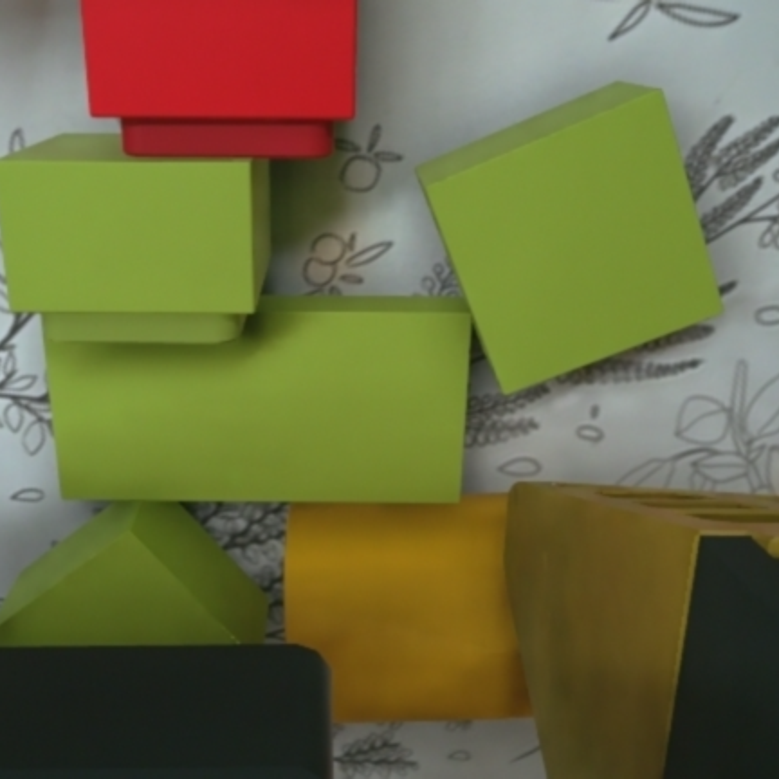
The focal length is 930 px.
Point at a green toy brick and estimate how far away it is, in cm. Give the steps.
Position in the image: (581, 202)
Endpoints: (533, 117), (622, 351)
Size in the image = √((622 − 533)² + (351 − 117)²) = 250 px
Real size ≈ 3.5 cm
Depth = focal length × real size / size in the image = 930 × 3.5 / 250 = 13.0 cm
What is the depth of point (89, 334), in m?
0.12
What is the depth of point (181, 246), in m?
0.12
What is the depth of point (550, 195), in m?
0.12
